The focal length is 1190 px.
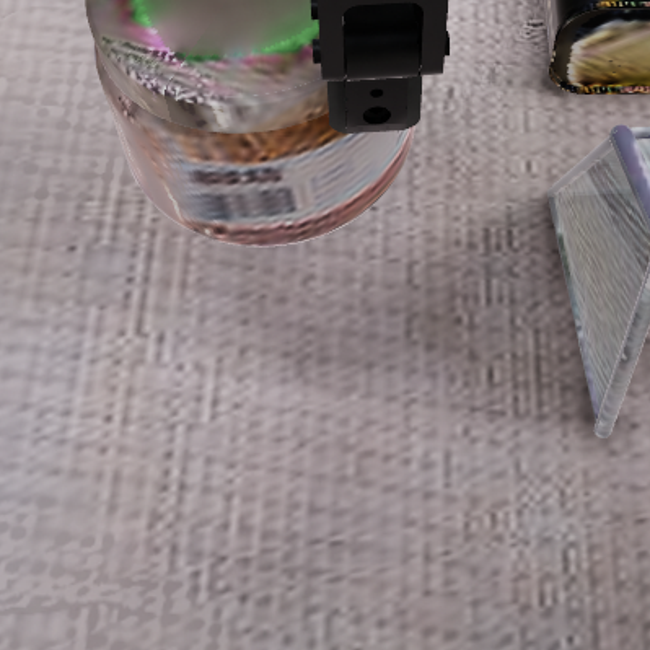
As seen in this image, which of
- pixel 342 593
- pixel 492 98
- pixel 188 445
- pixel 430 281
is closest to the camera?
pixel 342 593

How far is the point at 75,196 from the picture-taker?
1.539 feet

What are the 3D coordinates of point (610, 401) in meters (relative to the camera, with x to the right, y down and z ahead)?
(0.092, 0.025, 0.390)

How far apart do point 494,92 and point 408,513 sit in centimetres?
18.3

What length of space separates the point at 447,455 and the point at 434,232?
9.0 cm

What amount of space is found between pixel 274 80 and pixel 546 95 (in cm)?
23.2

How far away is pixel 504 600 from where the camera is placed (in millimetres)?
392

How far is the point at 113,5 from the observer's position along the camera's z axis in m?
0.29

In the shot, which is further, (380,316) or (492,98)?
(492,98)

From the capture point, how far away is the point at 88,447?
420 mm

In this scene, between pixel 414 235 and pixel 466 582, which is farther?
pixel 414 235

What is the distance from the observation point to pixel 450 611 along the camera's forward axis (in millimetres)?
391

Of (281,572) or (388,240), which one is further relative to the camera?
(388,240)

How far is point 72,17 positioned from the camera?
20.17 inches

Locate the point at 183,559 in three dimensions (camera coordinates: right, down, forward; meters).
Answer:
(-0.047, 0.078, 0.401)

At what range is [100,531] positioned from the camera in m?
0.41

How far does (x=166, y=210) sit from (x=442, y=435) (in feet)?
0.46

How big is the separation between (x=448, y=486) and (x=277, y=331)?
8.4 centimetres

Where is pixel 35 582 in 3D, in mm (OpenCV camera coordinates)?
(-96, 85, 399)

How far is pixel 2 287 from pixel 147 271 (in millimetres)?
55

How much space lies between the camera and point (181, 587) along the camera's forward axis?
397mm

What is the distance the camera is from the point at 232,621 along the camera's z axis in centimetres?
39.1

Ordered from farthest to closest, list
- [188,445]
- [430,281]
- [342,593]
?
[430,281] → [188,445] → [342,593]
